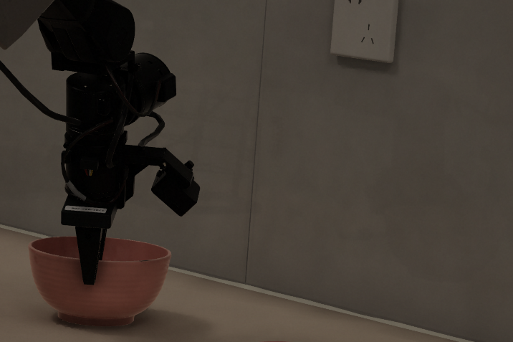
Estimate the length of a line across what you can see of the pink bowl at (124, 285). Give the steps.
Real size: about 13.3 cm
Opposite edges: (33, 278), (163, 284)
Size in the image = sqrt((163 - 33)^2 + (284 - 278)^2) = 130 px
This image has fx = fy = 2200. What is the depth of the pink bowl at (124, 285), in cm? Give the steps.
Depth = focal length * real size / size in the image = 2200 * 13.3 / 130 = 225.1 cm
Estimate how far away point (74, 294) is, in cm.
222.5
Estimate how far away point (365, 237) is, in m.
2.39
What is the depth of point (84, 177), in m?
2.14
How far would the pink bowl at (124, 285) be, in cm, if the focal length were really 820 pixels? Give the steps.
Depth = focal length * real size / size in the image = 820 * 13.3 / 130 = 83.9 cm
